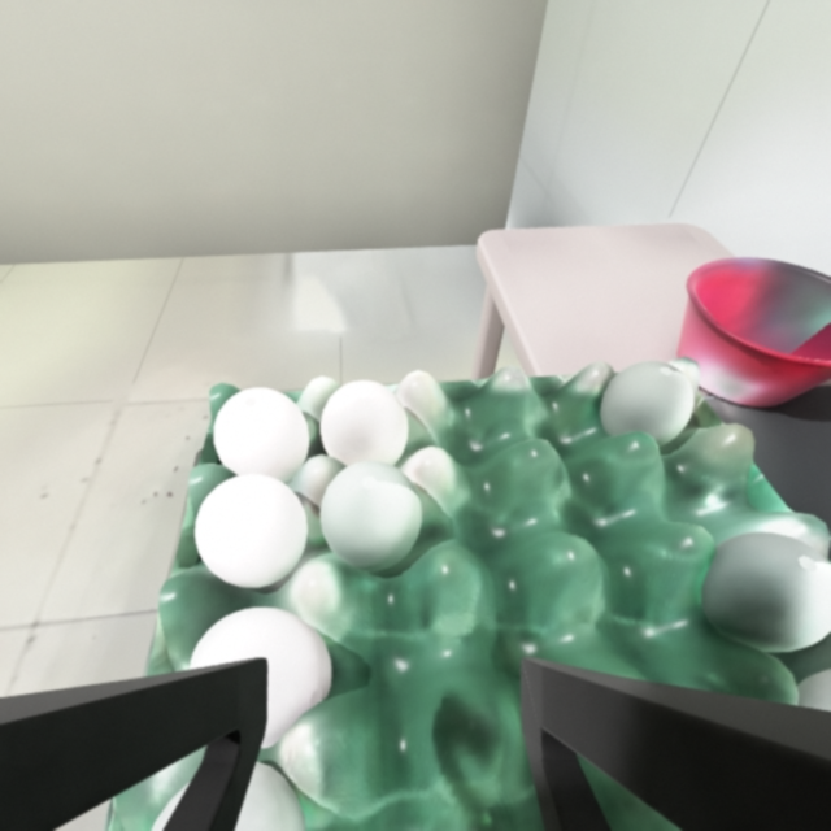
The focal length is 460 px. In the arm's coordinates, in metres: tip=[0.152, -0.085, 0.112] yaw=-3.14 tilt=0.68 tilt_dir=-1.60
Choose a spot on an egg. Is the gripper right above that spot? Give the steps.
Egg: pixel (266, 540)
Spot straight below the gripper: (395, 740)
Gap right in the picture ≈ -0.049 m
Gap up in the picture ≈ 0.057 m
Picture right, in the arm's axes = (cos(yaw), sin(yaw)) = (cos(-3.14), sin(-3.14)) = (-1.000, -0.002)
Picture up, in the arm's axes = (-sin(yaw), cos(yaw)) = (0.002, -1.000)
Move = gap right · picture right + gap up · picture up = -0.049 · (-1.000, -0.002) + 0.057 · (0.002, -1.000) = (0.049, -0.057) m
New position = tip + move = (0.152, -0.085) + (0.049, -0.057) = (0.201, -0.142) m
Distance to move = √(0.049² + (-0.057)²) = 0.075 m
Lined up (within 0.02 m)? 0.075 ≥ 0.02, so no
